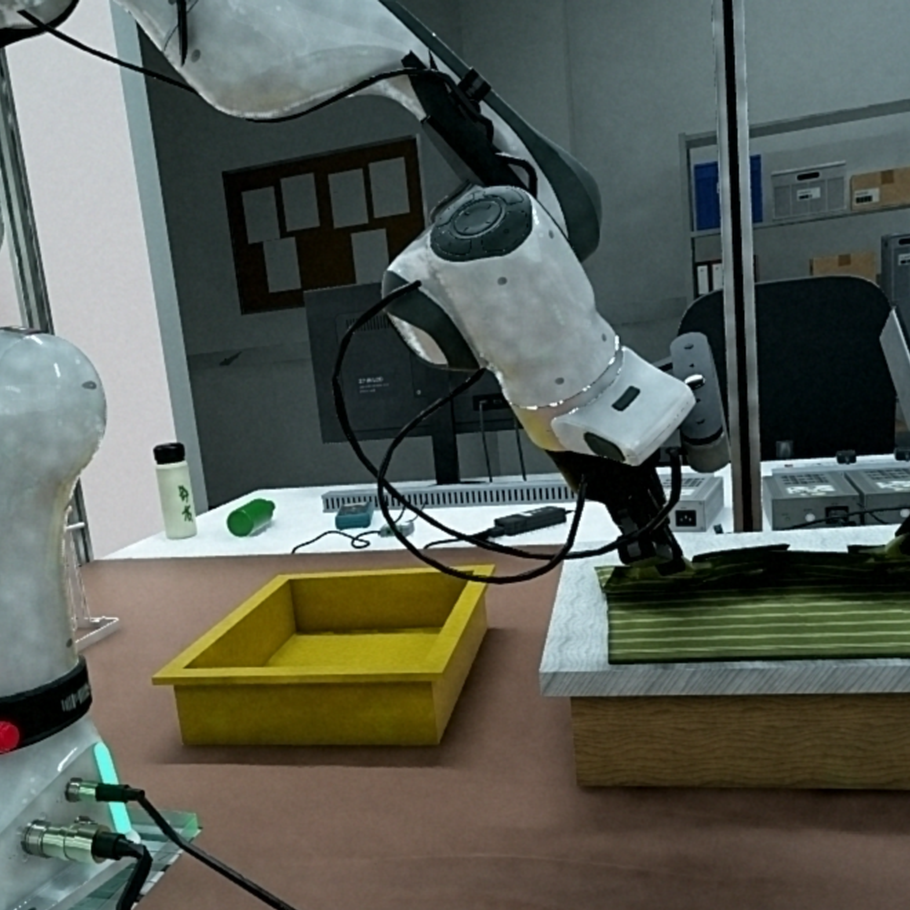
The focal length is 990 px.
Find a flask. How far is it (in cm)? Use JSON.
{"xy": [178, 519], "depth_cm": 203.1}
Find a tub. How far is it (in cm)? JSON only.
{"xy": [276, 673], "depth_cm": 90.9}
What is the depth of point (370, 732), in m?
0.91
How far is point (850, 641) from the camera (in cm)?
72.4
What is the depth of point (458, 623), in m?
0.99
